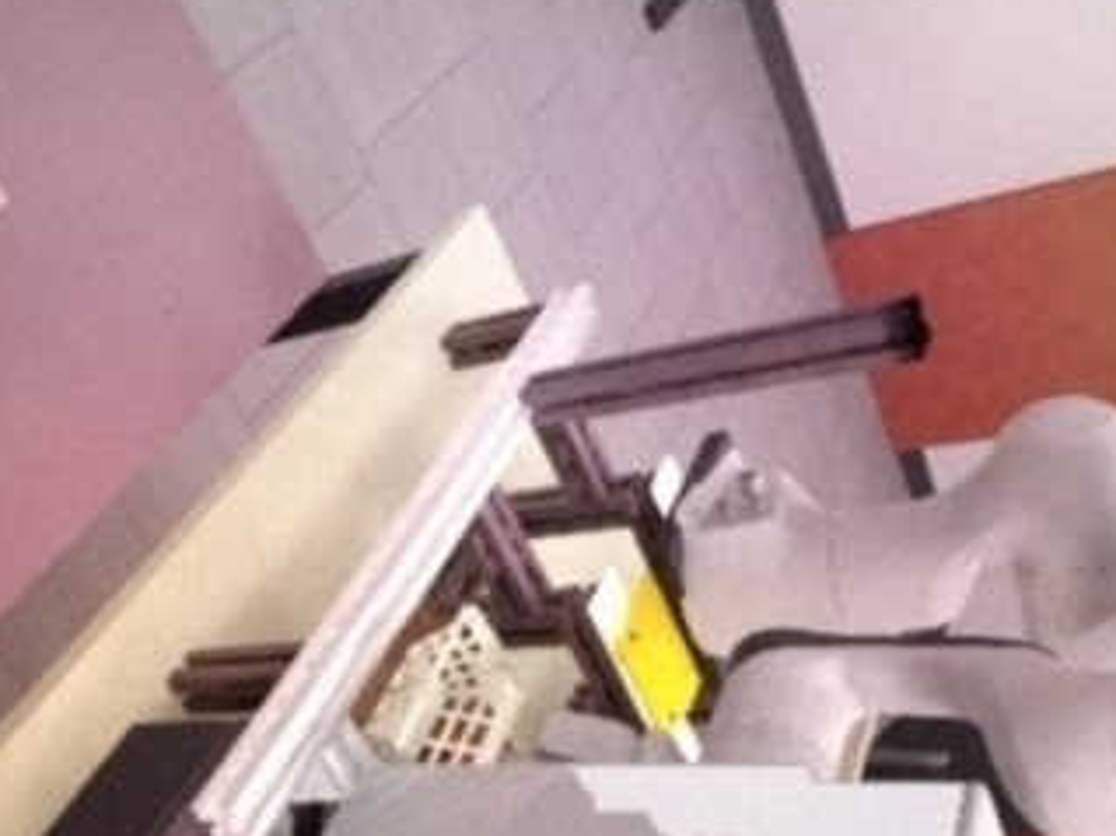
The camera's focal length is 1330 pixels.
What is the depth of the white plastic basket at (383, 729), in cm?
110.1
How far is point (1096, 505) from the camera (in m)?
1.04
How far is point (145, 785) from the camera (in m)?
0.94
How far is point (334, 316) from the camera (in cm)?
159.9
